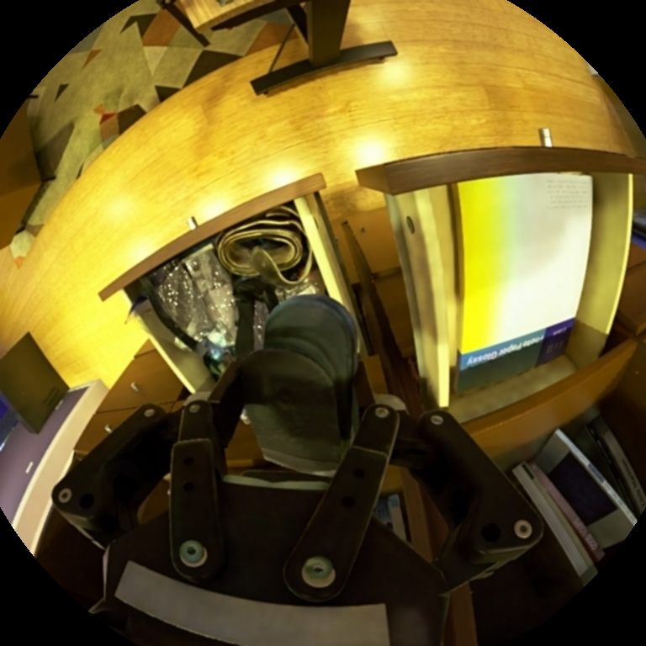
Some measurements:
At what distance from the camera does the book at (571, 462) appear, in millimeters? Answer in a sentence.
Seen from the camera, the book at (571, 462) lies at a depth of 188 millimeters.
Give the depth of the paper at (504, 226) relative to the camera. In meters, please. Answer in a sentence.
The depth of the paper at (504, 226) is 0.199 meters.
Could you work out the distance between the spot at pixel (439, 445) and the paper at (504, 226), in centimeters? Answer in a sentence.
In the real scene, the spot at pixel (439, 445) and the paper at (504, 226) are separated by 23.7 centimeters, point to point.
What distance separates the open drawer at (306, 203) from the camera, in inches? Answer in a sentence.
Along the camera's viewing axis, the open drawer at (306, 203) is 9.5 inches out.
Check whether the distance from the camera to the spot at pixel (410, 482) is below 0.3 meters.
Yes.
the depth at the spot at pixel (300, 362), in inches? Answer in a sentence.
Relative to the camera, the spot at pixel (300, 362) sits at a depth of 4.1 inches.
